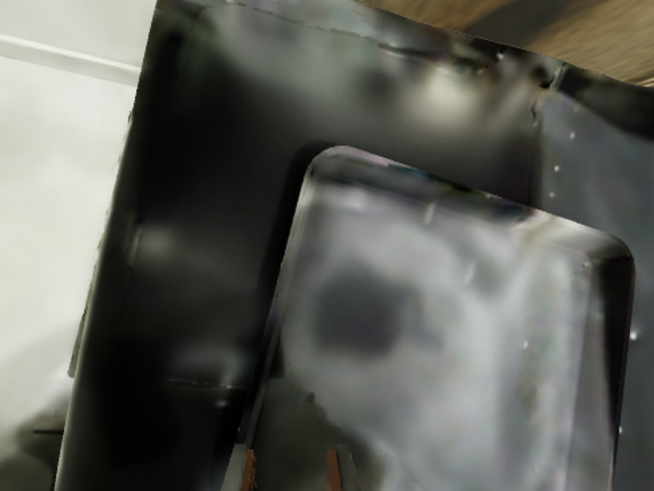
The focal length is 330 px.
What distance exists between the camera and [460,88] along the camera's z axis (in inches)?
8.18

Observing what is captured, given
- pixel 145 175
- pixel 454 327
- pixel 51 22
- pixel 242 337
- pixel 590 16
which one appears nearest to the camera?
pixel 145 175

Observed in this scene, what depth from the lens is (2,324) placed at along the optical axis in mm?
496

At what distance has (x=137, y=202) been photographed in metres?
0.154

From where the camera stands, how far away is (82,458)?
157mm

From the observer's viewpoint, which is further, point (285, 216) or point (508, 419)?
point (508, 419)

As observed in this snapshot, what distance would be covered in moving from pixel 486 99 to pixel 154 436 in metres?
0.266

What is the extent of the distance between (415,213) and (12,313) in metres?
0.646

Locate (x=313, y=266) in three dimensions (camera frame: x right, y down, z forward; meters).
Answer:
(-0.009, 0.008, 0.182)

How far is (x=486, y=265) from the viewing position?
219 millimetres

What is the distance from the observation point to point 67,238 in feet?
1.693

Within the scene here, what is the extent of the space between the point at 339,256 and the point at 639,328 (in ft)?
0.798

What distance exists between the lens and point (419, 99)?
200 mm

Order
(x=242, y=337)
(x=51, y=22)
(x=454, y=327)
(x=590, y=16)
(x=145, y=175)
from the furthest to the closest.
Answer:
1. (x=590, y=16)
2. (x=51, y=22)
3. (x=454, y=327)
4. (x=242, y=337)
5. (x=145, y=175)

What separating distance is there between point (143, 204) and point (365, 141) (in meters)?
0.126

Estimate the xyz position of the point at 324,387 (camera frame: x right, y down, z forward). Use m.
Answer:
(-0.004, 0.071, 0.189)

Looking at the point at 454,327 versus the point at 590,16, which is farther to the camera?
the point at 590,16

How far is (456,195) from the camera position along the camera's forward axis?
194 millimetres

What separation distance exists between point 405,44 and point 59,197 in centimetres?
59.5

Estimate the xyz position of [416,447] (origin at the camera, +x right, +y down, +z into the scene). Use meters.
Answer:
(0.046, 0.107, 0.209)

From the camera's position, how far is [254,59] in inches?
6.53

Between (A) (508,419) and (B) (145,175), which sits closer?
(B) (145,175)

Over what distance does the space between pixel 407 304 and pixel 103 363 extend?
15.9 cm
